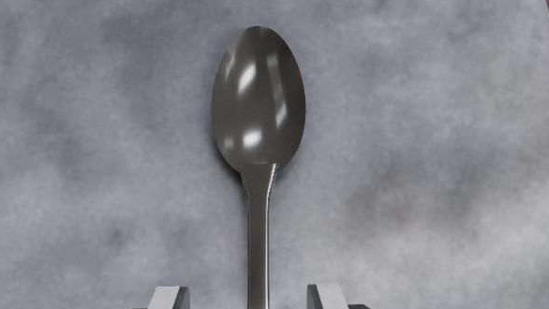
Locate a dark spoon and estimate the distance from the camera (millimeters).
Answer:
(273, 94), 190 millimeters

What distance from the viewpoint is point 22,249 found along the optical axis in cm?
18.8

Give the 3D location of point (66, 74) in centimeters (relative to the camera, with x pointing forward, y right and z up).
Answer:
(19.0, -5.7, 2.2)

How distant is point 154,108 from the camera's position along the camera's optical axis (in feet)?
0.62

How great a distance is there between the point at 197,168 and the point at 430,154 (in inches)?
2.52

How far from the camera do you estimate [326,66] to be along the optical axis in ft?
0.63

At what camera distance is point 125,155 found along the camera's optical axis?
7.47 inches

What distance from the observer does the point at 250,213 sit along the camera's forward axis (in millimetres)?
185

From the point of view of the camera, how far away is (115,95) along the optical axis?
0.19 m

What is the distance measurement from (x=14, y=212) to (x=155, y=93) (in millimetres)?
50

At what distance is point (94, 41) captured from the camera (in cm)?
19.1

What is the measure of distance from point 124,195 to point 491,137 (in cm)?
10.2

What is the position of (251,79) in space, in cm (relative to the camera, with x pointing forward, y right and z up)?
(19.0, -0.6, 2.1)

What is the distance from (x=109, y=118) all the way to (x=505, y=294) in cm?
11.9

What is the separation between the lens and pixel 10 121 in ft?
0.62
